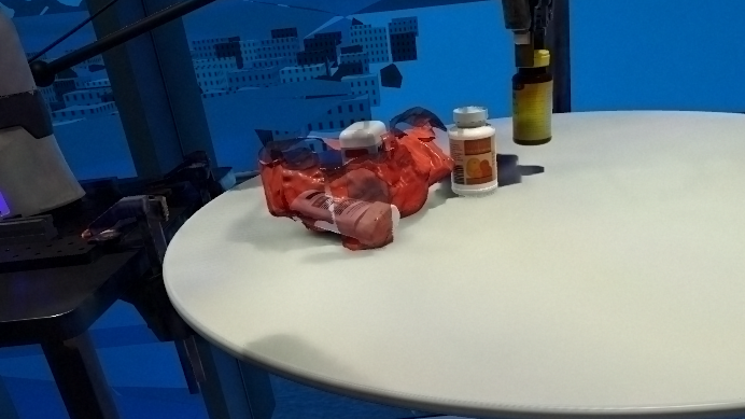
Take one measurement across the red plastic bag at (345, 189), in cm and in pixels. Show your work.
Actual size: about 21.9 cm
Edge pixels: (268, 208), (455, 163)
Size in pixels = sqrt((455 - 268)^2 + (208 - 163)^2) = 192 px
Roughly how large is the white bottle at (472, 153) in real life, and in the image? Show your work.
Actual size: about 7.9 cm
Edge pixels: (471, 126), (476, 195)
Size in pixels = sqrt((476 - 471)^2 + (195 - 126)^2) = 69 px
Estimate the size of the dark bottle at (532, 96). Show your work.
Actual size: about 9.0 cm
Edge pixels: (532, 68), (533, 145)
Size in pixels = sqrt((533 - 532)^2 + (145 - 68)^2) = 77 px
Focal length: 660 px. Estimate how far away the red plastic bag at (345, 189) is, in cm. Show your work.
Distance = focal length * actual size / size in pixels = 660 * 21.9 / 192 = 75.3 cm
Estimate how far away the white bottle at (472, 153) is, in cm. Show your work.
Distance = focal length * actual size / size in pixels = 660 * 7.9 / 69 = 75.6 cm
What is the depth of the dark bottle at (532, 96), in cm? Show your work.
Distance = focal length * actual size / size in pixels = 660 * 9.0 / 77 = 77.1 cm
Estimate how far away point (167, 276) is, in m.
0.64
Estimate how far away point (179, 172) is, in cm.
91.7
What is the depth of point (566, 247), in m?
0.61
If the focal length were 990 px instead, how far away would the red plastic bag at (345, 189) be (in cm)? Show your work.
Distance = focal length * actual size / size in pixels = 990 * 21.9 / 192 = 112.9 cm
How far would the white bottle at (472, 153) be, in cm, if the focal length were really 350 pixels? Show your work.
Distance = focal length * actual size / size in pixels = 350 * 7.9 / 69 = 40.1 cm
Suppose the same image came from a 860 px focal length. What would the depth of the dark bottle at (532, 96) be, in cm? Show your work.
Distance = focal length * actual size / size in pixels = 860 * 9.0 / 77 = 100.5 cm
